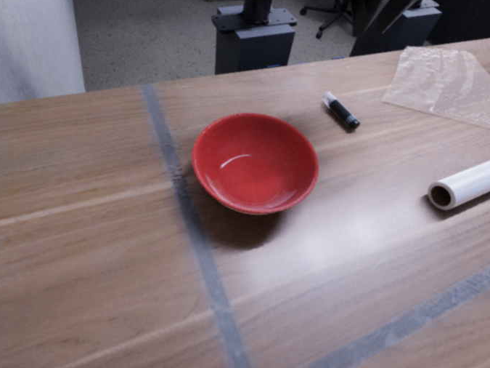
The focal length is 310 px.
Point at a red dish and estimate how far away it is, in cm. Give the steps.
Pixel: (250, 171)
Endpoints: (192, 163), (318, 163)
Span in pixels = 318 − 192 = 126 px
Physical span ≈ 16.1 cm
Depth = focal length × physical span / span in pixels = 310 × 16.1 / 126 = 39.6 cm
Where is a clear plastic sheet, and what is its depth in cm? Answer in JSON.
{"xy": [454, 89], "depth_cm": 64.5}
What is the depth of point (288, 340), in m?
0.318
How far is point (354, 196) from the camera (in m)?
0.442
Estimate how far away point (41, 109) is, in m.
0.469
